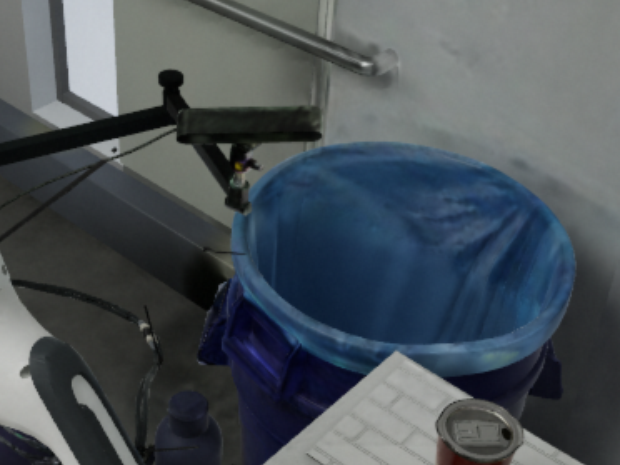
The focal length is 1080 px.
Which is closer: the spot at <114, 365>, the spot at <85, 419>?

That's the spot at <85, 419>.

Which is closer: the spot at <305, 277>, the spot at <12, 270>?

That's the spot at <305, 277>.

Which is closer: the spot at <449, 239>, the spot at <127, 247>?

That's the spot at <449, 239>.

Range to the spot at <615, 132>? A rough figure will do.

1.8m or so.

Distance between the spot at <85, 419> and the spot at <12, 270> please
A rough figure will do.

Somewhere around 2.2m.

